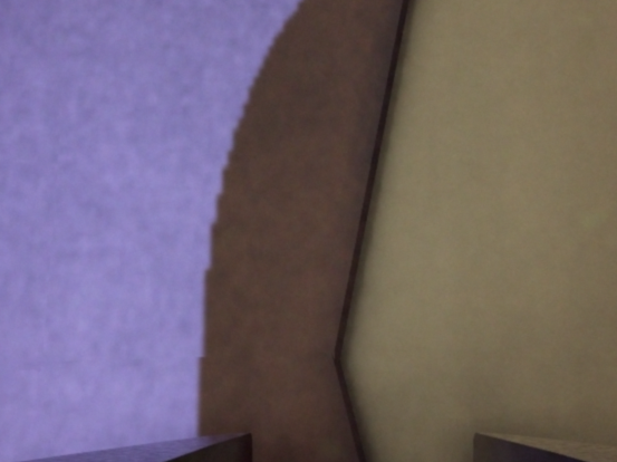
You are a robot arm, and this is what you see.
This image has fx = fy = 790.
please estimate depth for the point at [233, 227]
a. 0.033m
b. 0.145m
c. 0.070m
b
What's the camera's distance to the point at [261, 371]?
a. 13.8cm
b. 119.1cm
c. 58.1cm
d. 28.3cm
a
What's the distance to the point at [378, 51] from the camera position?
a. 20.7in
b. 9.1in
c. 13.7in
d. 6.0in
d
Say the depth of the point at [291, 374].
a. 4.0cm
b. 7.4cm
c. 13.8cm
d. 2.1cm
c
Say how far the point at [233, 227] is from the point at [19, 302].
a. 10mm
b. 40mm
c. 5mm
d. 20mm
b
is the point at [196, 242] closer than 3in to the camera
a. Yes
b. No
b
